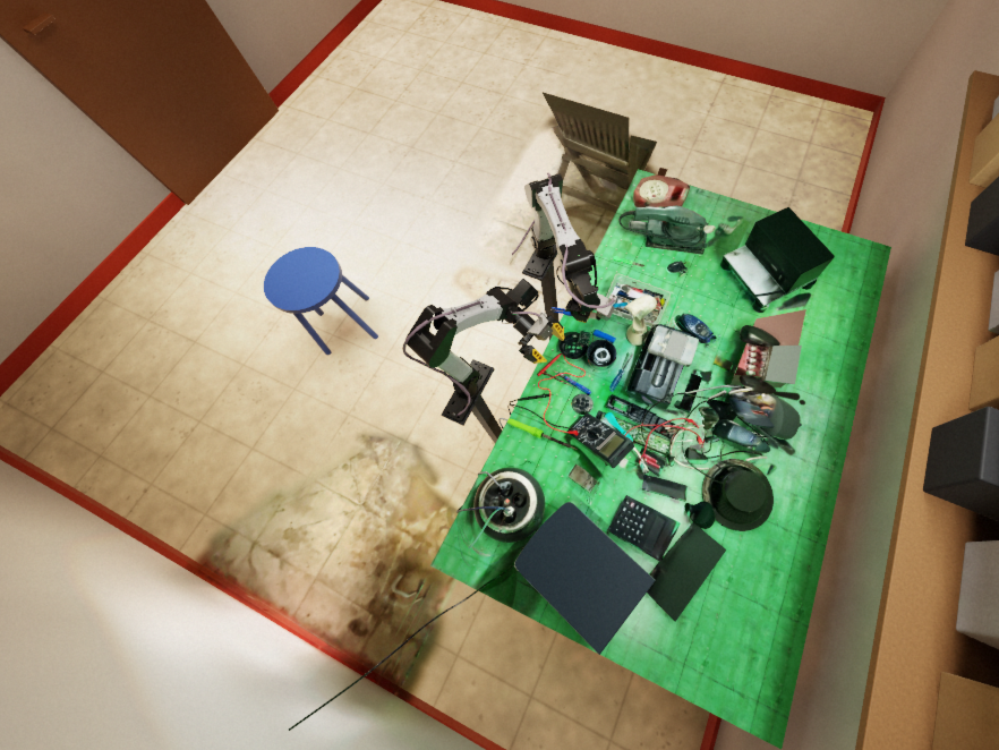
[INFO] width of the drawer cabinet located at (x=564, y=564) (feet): 1
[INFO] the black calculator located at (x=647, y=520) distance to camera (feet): 4
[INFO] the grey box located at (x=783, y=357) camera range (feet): 4
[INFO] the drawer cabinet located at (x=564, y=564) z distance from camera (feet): 4
